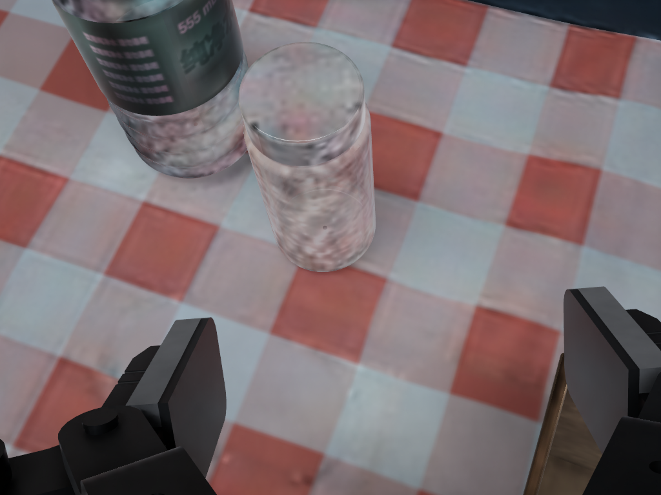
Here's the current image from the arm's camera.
On which side, left or right, of the fingers is the surface at (612, 13)?
right
What's the horizontal offset of the surface at (477, 179) from the tool tip in this view? Answer in inches. Round it.
2 right
Where does the surface at (21, 294) sit laterally compared with the fingertips? Answer in inches. Round it.
6 left
Is the surface at (612, 13) still farther away than 7.6 inches along the line the tool tip is pointing?
yes
Homework: in the wrist camera image, how far above or below the gripper axis is the surface at (612, 13)? Answer in inches. Round it.
2 up
How far should the end effector advance along its axis to be level with the surface at (477, 179)? Answer in inches. Round it. Digits only.
9
In the approach direction, what's the distance between the fingertips and the surface at (21, 294)? Answer in inches. Round it. Digits only.
7
